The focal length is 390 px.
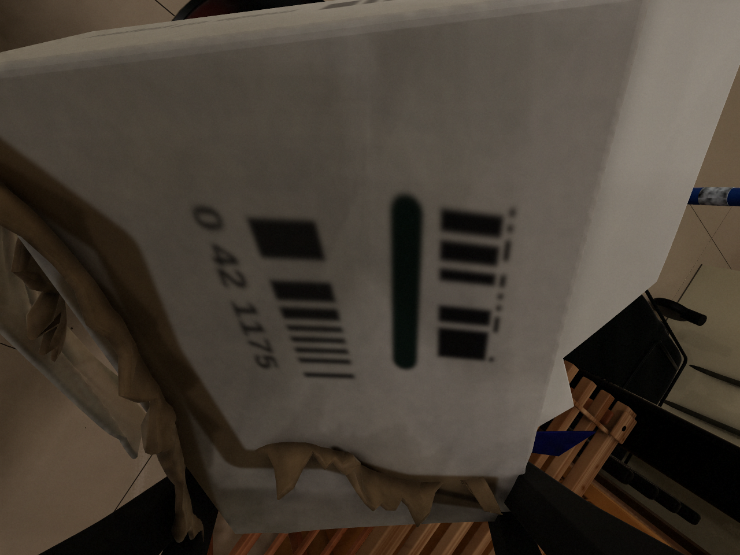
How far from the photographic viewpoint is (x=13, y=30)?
555 millimetres

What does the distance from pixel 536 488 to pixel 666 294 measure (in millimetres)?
1573

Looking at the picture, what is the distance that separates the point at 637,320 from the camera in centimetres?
91.6

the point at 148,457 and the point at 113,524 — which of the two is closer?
the point at 113,524

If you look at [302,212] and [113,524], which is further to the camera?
[113,524]

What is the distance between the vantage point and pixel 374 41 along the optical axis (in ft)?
0.099

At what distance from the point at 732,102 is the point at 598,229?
5.457ft

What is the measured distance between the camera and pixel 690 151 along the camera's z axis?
66 millimetres

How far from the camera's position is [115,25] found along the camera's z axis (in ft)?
1.960

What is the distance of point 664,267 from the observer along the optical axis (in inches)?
49.95

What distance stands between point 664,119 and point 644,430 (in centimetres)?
59.8

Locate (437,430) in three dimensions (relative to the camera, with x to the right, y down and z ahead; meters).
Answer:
(0.012, 0.026, 0.066)

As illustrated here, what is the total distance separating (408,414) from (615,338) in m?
1.012

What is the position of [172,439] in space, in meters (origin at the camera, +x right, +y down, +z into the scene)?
(-0.029, 0.024, 0.057)

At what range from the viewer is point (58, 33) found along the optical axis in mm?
574

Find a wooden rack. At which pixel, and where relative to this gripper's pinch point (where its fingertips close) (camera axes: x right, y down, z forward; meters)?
(607, 433), offset (0.321, 0.160, 0.415)

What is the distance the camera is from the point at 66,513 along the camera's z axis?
731 millimetres

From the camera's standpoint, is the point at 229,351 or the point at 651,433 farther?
the point at 651,433
